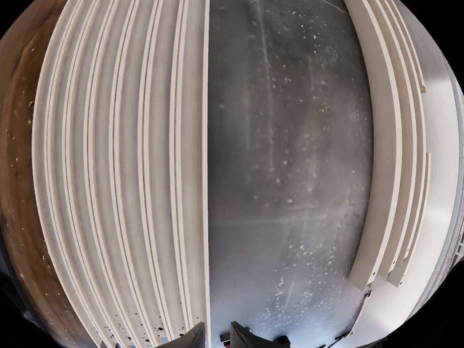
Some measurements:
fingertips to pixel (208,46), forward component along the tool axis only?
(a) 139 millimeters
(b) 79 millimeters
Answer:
b
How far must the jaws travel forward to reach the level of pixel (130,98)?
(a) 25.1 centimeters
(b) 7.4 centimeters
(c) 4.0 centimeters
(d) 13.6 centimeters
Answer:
c
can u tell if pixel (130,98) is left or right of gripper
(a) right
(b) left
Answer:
b
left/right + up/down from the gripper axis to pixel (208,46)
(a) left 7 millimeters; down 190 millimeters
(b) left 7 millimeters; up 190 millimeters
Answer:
b
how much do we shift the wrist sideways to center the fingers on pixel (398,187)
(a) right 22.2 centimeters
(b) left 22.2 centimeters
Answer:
a
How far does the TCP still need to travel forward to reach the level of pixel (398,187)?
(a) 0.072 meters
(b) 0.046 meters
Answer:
a
